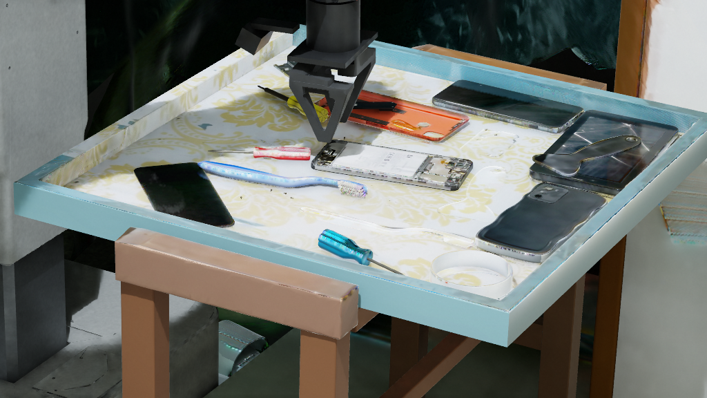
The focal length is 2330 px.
the phone seen at x=392, y=162 depth (from camera): 2.5 m
nearest to cam (point x=401, y=59|point x=442, y=305): point x=442, y=305
point x=135, y=171 depth estimate: 2.5 m
3D dist point x=532, y=200 to the phone seen at x=392, y=162: 0.2 m
depth to point x=532, y=200: 2.4 m
viewer distance to the blue toothbrush seen at x=247, y=175: 2.5 m
